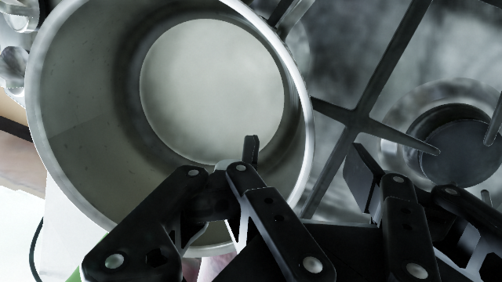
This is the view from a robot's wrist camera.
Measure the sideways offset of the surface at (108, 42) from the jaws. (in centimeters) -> 13.3 centimeters left, approximately.
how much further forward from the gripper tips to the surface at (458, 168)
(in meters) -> About 0.102 meters.
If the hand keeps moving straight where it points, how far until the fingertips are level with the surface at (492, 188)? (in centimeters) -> 13.6 centimeters more.
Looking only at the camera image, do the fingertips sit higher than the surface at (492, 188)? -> Yes.
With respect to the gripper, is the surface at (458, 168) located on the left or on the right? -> From what I can see, right.
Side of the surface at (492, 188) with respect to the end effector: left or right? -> Right.
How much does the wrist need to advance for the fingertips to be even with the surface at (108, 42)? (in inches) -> Estimated 2.8 inches.
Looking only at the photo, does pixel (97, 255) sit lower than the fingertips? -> Yes.
